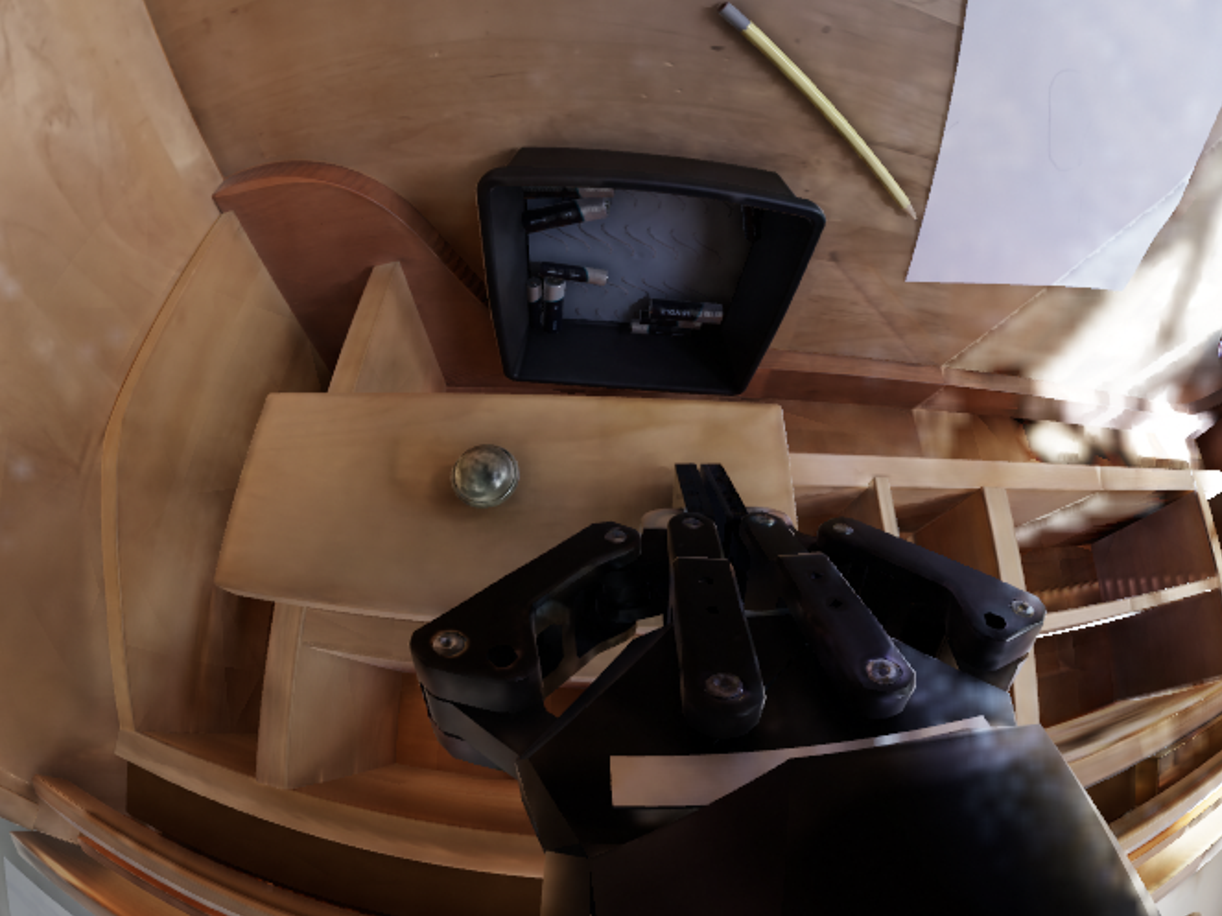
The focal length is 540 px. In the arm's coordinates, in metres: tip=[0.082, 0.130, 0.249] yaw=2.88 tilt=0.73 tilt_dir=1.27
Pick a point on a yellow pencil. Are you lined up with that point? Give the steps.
Yellow pencil: at (810, 89)
Where the gripper would land if lowered straight down: (674, 165)
Gap right in the picture ≈ 0.062 m
Gap up in the picture ≈ 0.054 m
Picture right, in the arm's axes = (cos(yaw), sin(yaw)) = (cos(2.88), sin(2.88)) = (-0.966, 0.259)
Picture up, in the arm's axes = (-sin(yaw), cos(yaw)) = (-0.259, -0.966)
Move = gap right × picture right + gap up × picture up = 0.062 × (-0.966, 0.259) + 0.054 × (-0.259, -0.966) = (-0.074, -0.036) m
Target = tip + move = (0.082, 0.130) + (-0.074, -0.036) = (0.008, 0.094) m
Length of the move = √((-0.074)² + (-0.036)²) = 0.082 m
Lined up (within 0.02 m)? 0.082 ≥ 0.02, so no
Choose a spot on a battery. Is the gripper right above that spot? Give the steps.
Battery: at (540, 218)
Where the gripper would land if lowered straight down: (674, 165)
Gap right in the picture ≈ -0.072 m
Gap up in the picture ≈ -0.035 m
Picture right, in the arm's axes = (cos(yaw), sin(yaw)) = (cos(2.88), sin(2.88)) = (-0.966, 0.259)
Picture up, in the arm's axes = (-sin(yaw), cos(yaw)) = (-0.259, -0.966)
Move = gap right × picture right + gap up × picture up = -0.072 × (-0.966, 0.259) + (-0.035) × (-0.259, -0.966) = (0.079, 0.015) m
Target = tip + move = (0.082, 0.130) + (0.079, 0.015) = (0.161, 0.145) m
Length of the move = √(0.079² + 0.015²) = 0.080 m
Lined up (within 0.02 m)? 0.080 ≥ 0.02, so no
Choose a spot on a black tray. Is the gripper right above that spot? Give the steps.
Black tray: at (655, 244)
Where the gripper would land if lowered straight down: (674, 165)
Gap right in the picture ≈ -0.005 m
Gap up in the picture ≈ -0.065 m
Picture right, in the arm's axes = (cos(yaw), sin(yaw)) = (cos(2.88), sin(2.88)) = (-0.966, 0.259)
Picture up, in the arm's axes = (-sin(yaw), cos(yaw)) = (-0.259, -0.966)
Move = gap right × picture right + gap up × picture up = -0.005 × (-0.966, 0.259) + (-0.065) × (-0.259, -0.966) = (0.022, 0.061) m
Target = tip + move = (0.082, 0.130) + (0.022, 0.061) = (0.104, 0.191) m
Length of the move = √(0.022² + 0.061²) = 0.065 m
Lined up (within 0.02 m)? 0.065 ≥ 0.02, so no
